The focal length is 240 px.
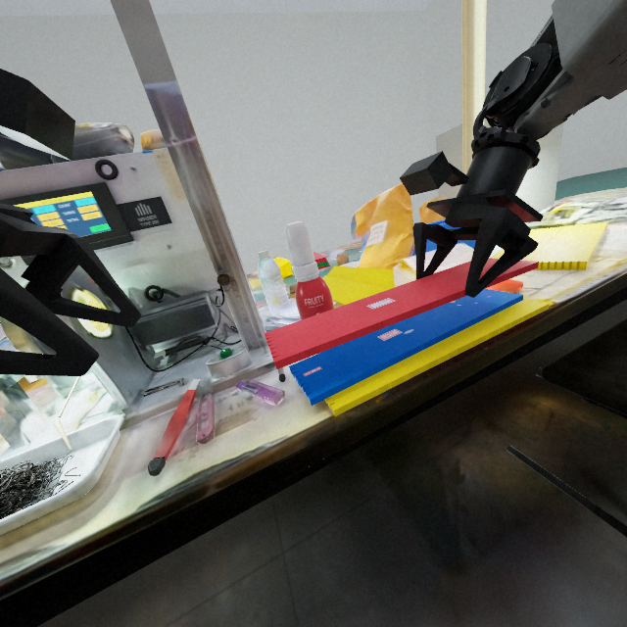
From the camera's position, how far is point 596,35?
0.602 ft

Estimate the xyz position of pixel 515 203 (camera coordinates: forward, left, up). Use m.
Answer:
(0.235, -0.199, 0.108)

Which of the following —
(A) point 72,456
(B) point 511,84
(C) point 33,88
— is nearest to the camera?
(C) point 33,88

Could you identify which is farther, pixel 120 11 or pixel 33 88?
pixel 120 11

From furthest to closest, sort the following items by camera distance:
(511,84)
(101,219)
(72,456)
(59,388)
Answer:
(59,388), (101,219), (72,456), (511,84)

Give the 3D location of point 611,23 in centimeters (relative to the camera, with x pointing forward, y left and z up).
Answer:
(17.6, -22.0, 21.4)

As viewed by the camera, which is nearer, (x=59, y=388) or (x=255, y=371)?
(x=255, y=371)

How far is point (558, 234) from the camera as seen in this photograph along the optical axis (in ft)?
1.91

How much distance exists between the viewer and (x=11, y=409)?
29.3 cm

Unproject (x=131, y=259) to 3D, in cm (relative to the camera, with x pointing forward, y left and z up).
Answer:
(38.2, 29.0, 8.7)

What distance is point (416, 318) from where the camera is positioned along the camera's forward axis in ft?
1.14

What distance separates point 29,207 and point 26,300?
353 millimetres

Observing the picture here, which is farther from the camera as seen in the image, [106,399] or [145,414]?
[106,399]

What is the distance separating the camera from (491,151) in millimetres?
258

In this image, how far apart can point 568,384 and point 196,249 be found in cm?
86.1

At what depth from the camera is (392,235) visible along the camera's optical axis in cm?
55.8

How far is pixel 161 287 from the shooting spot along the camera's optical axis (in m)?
0.41

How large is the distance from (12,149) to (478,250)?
1.957 feet

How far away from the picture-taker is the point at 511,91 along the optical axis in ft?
0.80

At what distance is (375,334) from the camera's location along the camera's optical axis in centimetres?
33.3

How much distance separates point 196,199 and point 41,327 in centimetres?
25.2

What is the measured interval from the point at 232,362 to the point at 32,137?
0.27 metres

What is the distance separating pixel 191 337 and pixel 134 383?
0.428 feet
